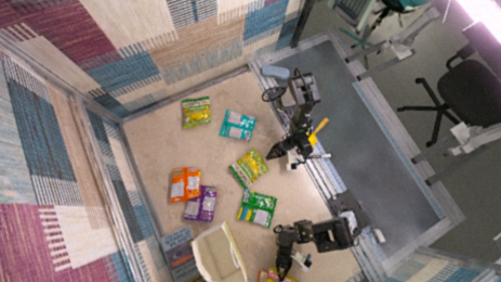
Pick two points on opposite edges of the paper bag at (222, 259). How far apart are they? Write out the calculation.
True size ~ 17.1 cm
Endpoints: (199, 271), (239, 251)
Apparent size = sqrt((239 - 199)**2 + (271 - 251)**2) = 45 px
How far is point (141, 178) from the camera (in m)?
1.257
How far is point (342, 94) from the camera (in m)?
1.482
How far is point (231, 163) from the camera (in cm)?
129.1
